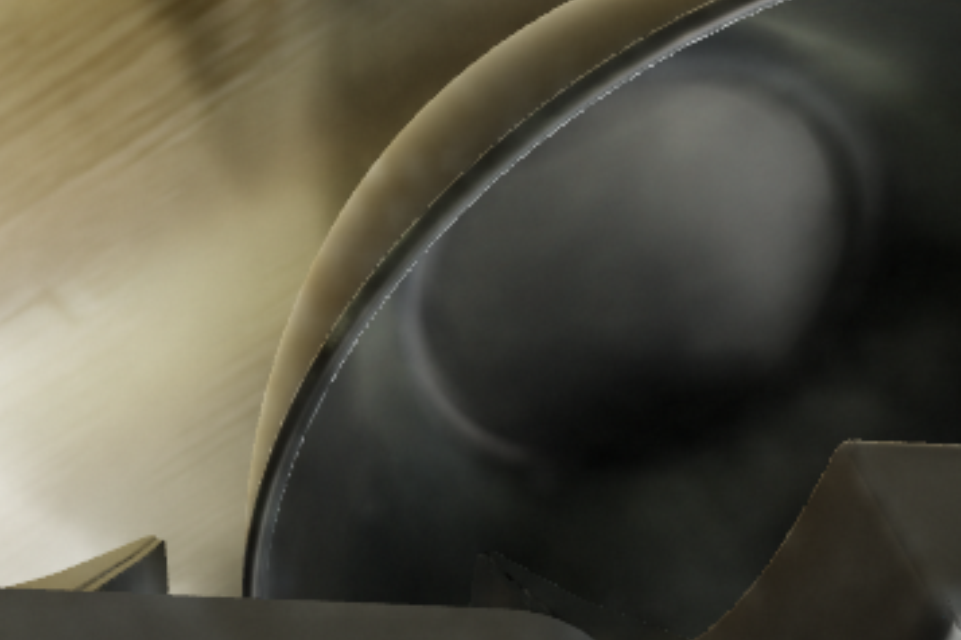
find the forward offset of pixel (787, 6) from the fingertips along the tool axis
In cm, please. 6.5 cm
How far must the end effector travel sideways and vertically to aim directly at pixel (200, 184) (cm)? 2.3 cm to the left, 2.9 cm up
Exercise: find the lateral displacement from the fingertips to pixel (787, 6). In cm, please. 7.5 cm to the right
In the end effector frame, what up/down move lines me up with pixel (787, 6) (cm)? 6.0 cm up
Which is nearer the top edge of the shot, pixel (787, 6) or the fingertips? pixel (787, 6)
